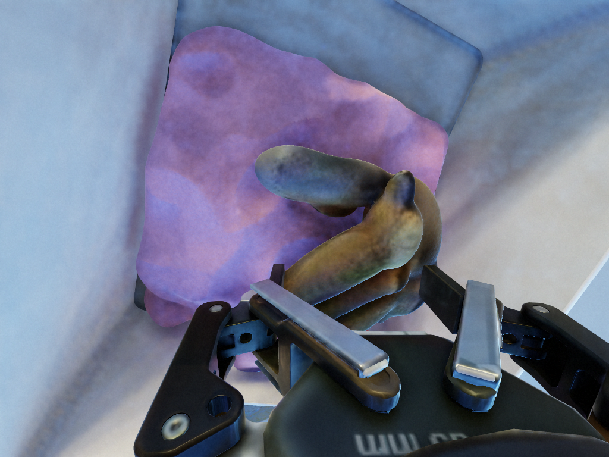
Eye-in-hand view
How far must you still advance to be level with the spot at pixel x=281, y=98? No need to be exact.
4 centimetres.

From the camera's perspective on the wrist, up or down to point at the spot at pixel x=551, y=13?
Up.

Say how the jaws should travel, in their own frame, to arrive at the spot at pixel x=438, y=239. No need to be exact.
6 centimetres to the right / 2 centimetres up / 1 centimetre forward.

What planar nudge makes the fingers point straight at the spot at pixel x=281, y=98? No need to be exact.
5 centimetres to the left / 11 centimetres up.

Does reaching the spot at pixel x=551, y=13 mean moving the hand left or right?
Right.

